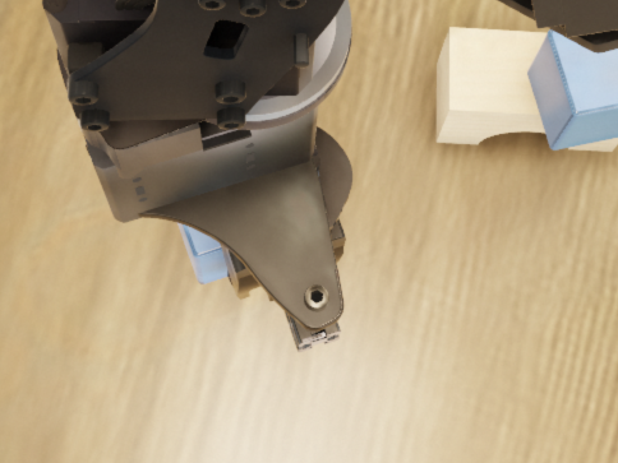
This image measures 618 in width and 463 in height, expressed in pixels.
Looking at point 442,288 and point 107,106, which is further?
point 442,288

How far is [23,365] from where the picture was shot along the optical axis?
0.398 metres

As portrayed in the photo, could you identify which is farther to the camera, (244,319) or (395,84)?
(395,84)

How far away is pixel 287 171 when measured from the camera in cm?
27.7

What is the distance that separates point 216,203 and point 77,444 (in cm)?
14.8

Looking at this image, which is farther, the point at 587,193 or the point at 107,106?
the point at 587,193

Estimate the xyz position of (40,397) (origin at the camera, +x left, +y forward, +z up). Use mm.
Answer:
(85, 395, -53)

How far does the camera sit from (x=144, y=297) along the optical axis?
40.6cm

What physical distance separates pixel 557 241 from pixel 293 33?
24.6cm

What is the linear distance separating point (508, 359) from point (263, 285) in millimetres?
159

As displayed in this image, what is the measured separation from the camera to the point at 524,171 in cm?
42.6

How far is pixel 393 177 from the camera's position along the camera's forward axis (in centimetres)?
42.3

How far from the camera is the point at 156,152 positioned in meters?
0.238

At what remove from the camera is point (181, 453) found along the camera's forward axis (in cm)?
39.2

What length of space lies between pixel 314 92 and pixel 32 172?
207mm

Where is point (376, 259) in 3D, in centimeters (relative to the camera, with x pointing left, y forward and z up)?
(-2.2, 41.4, -0.9)

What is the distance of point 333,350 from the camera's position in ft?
1.326

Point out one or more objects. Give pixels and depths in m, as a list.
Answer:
- wooden bridge block (485, 79): 0.403 m
